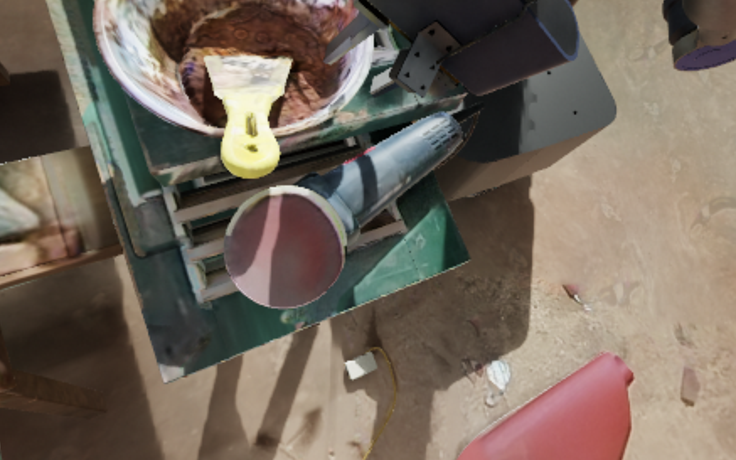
Depth estimate for the angle grinder at (268, 243), please.
[A] 66.9 cm
[B] 140.1 cm
[C] 293.0 cm
[D] 32.0 cm
D

What depth would a depth sensor at the camera report for the yellow handled putty knife at (251, 88)?
[A] 37.5 cm
[B] 17.4 cm
A

How far does the camera sit from point (266, 273)?
[A] 65.1 cm
[B] 15.8 cm
[C] 32.0 cm
[D] 7.8 cm
C

I need to know which is nearer the camera, point (405, 139) or point (410, 31).
[A] point (410, 31)
[B] point (405, 139)
A

Estimate the camera's range to point (497, 167).
[A] 427.9 cm
[B] 880.3 cm
[C] 208.0 cm
[D] 101.1 cm
D

What's the depth to point (507, 42)?
[A] 27.1 cm
[B] 12.8 cm
A

Distance of the angle grinder at (268, 243) relative to the yellow handled putty knife at (251, 88)?
[A] 24.0 cm
[B] 14.6 cm
[C] 8.9 cm
[D] 39.4 cm
B

Tell me how far into the scene point (421, 112) sits, measured from the camera.
[A] 335.5 cm
[B] 173.3 cm
[C] 89.5 cm
[D] 46.2 cm
D

